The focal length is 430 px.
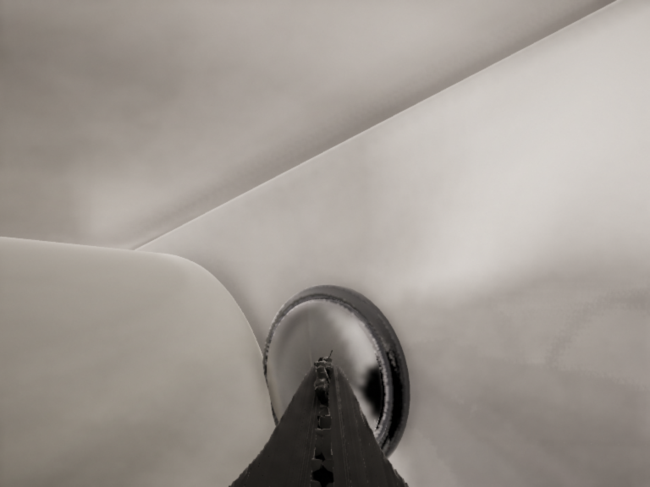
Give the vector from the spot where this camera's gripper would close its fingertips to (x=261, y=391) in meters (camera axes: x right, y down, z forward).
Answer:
(-0.018, 0.012, 0.029)

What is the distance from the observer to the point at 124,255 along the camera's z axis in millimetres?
137

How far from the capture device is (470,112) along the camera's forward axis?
9.8cm

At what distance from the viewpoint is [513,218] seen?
8.9 cm

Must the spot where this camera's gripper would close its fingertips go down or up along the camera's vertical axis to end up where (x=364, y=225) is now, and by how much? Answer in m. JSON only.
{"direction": "up", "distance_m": 0.036}

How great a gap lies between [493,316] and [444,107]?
5.0 centimetres

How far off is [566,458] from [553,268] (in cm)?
3.5

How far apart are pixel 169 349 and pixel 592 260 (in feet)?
0.318

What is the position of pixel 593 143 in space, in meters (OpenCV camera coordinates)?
(0.050, -0.019, 0.081)

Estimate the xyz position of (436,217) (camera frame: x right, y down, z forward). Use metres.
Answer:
(0.026, -0.006, 0.101)

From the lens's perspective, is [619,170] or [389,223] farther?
[389,223]

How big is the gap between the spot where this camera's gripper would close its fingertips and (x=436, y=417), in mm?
26

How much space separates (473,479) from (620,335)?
42 mm

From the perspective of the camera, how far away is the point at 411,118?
0.109 m

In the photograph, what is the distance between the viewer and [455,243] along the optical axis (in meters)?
0.097

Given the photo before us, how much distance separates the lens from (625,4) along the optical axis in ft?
0.267

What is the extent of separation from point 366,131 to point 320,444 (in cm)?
8.6

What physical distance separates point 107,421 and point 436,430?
7.1 centimetres

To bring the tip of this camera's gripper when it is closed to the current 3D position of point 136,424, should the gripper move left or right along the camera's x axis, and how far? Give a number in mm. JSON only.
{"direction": "left", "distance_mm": 41}

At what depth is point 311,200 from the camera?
0.422 ft

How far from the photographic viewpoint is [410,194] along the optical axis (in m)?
0.106

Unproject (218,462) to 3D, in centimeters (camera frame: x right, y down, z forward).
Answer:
(-2.6, 5.5, 10.8)

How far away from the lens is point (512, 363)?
0.285 ft

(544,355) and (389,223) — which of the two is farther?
(389,223)
